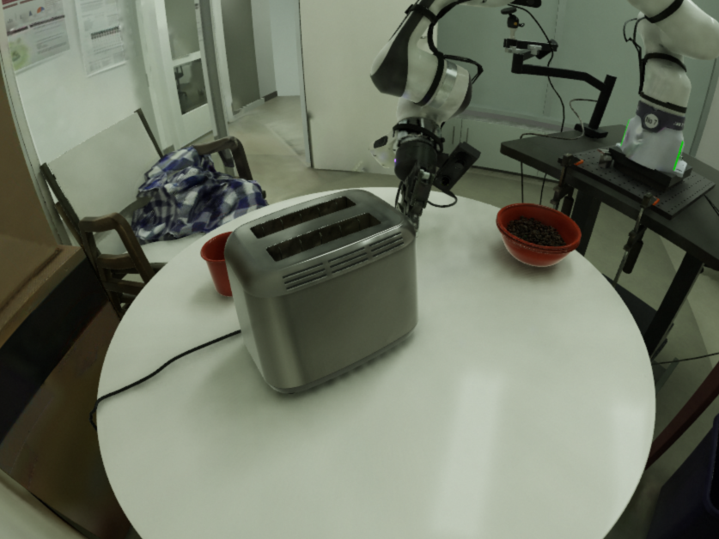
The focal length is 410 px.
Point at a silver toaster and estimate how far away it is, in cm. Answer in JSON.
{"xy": [319, 288], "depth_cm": 42.1}
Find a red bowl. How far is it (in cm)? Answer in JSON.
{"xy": [545, 214], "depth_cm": 77.1}
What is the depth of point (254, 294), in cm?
39.9
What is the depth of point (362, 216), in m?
0.482
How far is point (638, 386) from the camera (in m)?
0.530
